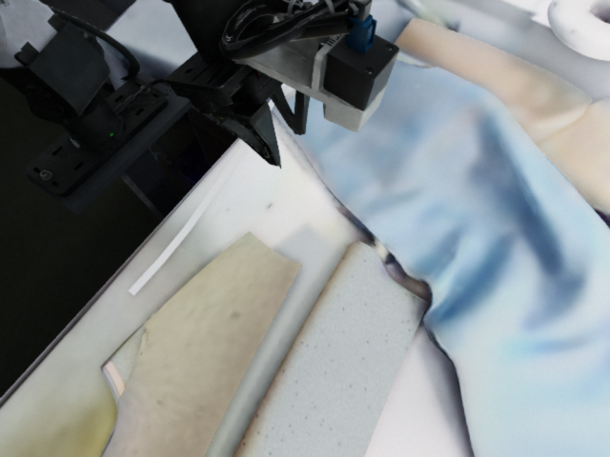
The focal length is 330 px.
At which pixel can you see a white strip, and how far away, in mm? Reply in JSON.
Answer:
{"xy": [196, 217], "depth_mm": 433}

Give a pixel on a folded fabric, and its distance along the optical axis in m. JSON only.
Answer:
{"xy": [307, 391], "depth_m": 0.343}

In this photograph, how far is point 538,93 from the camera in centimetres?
42.6

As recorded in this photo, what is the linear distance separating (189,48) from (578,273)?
790 millimetres

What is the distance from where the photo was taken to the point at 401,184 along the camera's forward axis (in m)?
0.433

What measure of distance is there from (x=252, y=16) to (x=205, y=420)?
1.194ft

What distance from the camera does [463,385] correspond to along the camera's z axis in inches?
13.78

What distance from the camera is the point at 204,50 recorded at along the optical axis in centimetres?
21.1

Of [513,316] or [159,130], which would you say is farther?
[159,130]

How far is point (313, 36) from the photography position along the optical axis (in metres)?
0.166

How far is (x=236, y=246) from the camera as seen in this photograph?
0.410 metres

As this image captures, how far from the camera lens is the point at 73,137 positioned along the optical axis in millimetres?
421

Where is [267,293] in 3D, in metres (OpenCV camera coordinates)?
(-0.045, 0.078, 0.390)

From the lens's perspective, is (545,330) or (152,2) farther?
(152,2)

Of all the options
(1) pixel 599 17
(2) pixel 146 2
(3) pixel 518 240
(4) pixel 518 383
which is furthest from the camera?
(2) pixel 146 2

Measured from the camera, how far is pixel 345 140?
48.0 centimetres

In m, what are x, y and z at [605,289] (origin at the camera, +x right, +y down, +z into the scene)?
(0.341, 0.070, 0.369)

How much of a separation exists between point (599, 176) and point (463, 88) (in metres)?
0.206

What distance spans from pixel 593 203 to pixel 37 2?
662 mm
